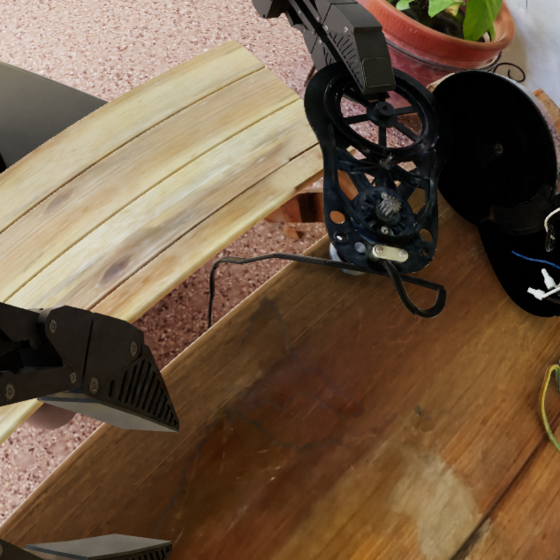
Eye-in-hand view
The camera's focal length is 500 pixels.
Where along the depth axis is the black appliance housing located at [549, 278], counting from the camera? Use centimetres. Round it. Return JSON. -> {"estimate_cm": 33}
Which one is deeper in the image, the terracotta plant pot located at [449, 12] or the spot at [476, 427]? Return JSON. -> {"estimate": "terracotta plant pot located at [449, 12]"}
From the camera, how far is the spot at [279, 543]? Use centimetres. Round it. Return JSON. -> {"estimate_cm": 28}
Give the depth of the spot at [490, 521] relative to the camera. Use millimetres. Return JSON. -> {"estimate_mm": 311}
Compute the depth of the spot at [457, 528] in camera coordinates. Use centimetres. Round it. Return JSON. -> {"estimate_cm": 30}
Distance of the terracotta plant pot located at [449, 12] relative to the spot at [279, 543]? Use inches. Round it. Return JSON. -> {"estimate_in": 56}
